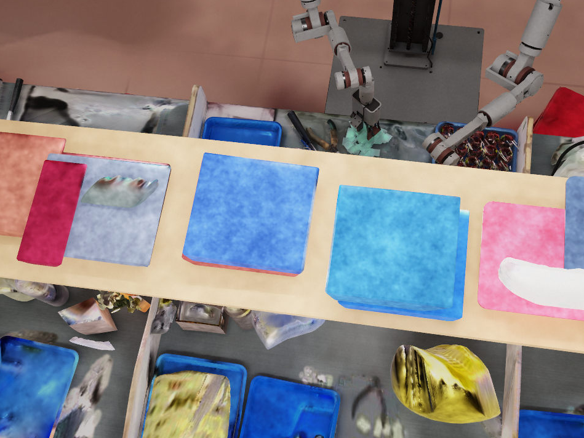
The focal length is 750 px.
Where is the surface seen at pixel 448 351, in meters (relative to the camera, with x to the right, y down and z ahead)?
(0.392, 0.333, 1.870)

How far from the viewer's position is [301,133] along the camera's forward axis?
231.1 centimetres

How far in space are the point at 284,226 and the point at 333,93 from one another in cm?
137.0

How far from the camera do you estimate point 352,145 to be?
7.537 ft

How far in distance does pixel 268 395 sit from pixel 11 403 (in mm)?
722

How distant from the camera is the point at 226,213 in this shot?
153.0cm

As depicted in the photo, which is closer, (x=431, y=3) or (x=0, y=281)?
(x=0, y=281)

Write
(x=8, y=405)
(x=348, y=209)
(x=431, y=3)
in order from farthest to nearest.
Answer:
(x=431, y=3)
(x=8, y=405)
(x=348, y=209)

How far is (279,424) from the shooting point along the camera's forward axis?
6.637 ft

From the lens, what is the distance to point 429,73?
9.155 feet

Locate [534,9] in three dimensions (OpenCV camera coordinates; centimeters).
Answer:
(62.2, -53.7, 190.5)

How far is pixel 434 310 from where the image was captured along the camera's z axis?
4.828 ft

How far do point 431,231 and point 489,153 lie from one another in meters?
0.84

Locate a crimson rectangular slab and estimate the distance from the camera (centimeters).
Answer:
(47, 226), 156.0 centimeters

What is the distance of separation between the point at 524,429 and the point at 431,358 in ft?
1.25

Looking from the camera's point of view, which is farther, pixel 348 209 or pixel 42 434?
pixel 42 434

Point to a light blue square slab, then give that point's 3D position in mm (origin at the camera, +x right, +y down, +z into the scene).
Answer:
(379, 244), at (172, 50, 1471)

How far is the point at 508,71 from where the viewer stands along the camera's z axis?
1996mm

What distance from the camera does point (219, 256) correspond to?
4.915ft
